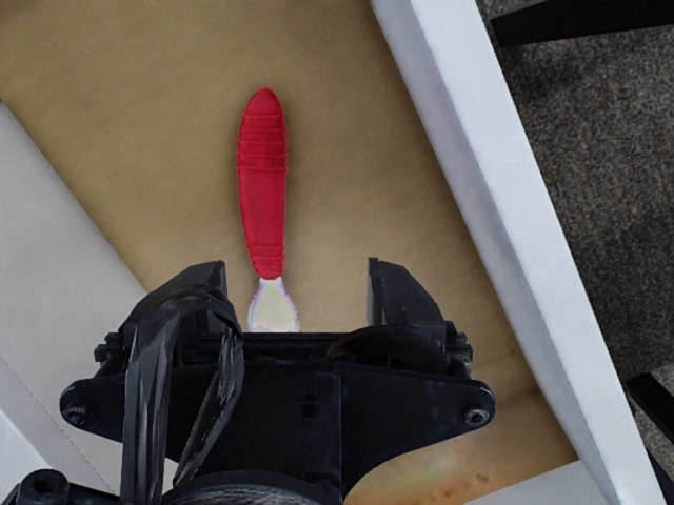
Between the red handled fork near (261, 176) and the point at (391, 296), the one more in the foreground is the point at (391, 296).
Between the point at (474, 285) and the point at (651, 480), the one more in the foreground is the point at (651, 480).
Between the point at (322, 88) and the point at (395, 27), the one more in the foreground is the point at (395, 27).
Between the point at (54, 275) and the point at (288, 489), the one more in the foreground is the point at (288, 489).
